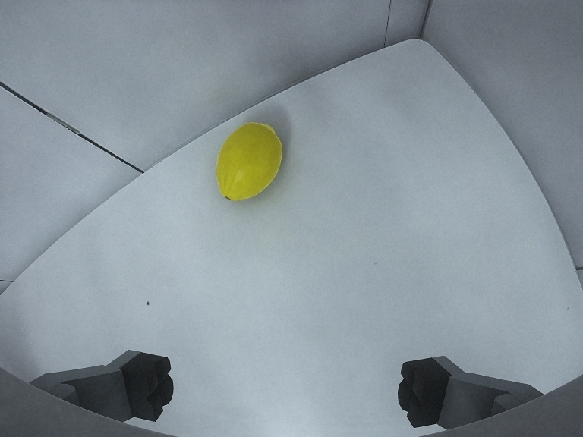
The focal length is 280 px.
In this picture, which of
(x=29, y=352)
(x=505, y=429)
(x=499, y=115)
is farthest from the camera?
(x=29, y=352)

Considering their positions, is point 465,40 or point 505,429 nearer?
point 505,429

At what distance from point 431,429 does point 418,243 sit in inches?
8.68

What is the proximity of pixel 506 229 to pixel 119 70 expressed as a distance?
43.9cm

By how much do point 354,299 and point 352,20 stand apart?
0.33 meters

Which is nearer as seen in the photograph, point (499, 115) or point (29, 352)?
point (499, 115)

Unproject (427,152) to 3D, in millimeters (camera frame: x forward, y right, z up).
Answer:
(298, 158, 77)

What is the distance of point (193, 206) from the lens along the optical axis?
324mm

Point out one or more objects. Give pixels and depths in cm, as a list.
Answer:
- yellow lemon (250, 173): 26.0 cm

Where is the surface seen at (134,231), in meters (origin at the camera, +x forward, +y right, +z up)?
(0.329, -0.203, -0.017)

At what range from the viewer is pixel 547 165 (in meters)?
0.24

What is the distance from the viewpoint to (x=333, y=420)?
25.2 centimetres

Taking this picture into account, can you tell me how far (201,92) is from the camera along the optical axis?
0.941 feet

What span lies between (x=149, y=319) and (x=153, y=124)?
0.23 metres

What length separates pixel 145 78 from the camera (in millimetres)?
227

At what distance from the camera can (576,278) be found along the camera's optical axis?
0.23 meters

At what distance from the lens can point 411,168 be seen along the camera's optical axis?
11.70 inches

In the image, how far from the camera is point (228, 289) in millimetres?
298
